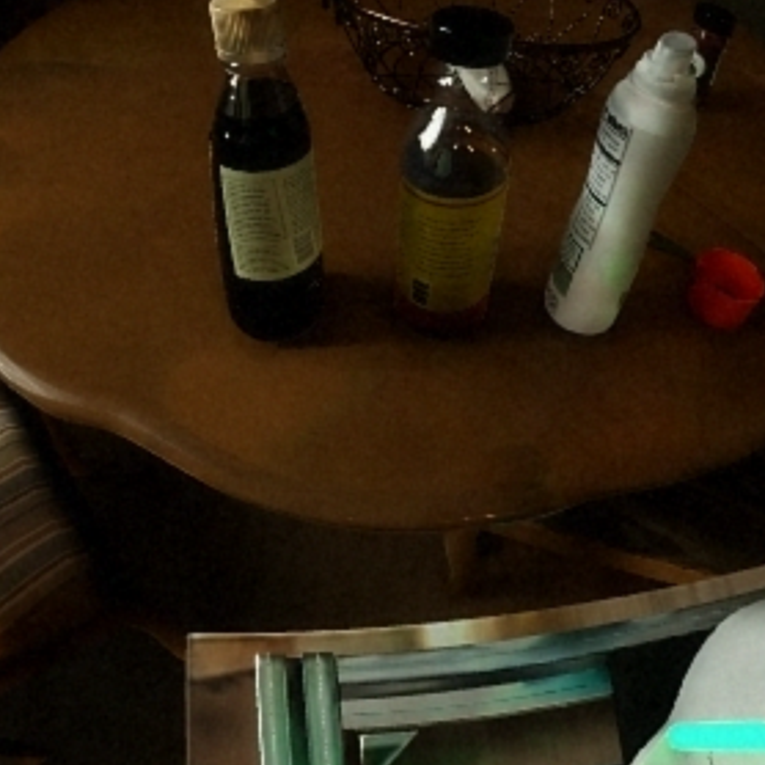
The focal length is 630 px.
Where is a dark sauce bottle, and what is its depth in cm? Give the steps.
Position in the image: (287, 205)
Edges: (212, 202), (316, 191)
Apparent size = sqrt((316 - 212)**2 + (202 - 191)**2) = 105 px
Physical size ~ 5.6 cm
Depth = focal length * physical size / apparent size = 630 * 5.6 / 105 = 33.6 cm
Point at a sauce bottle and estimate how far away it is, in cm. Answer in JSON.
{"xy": [458, 199], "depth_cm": 31.2}
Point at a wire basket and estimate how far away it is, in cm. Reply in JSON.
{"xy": [397, 23], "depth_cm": 45.1}
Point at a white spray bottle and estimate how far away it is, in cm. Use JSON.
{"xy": [653, 122], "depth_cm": 28.5}
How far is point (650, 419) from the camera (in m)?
0.38
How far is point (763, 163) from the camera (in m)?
0.58
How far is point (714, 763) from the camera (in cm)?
19.6
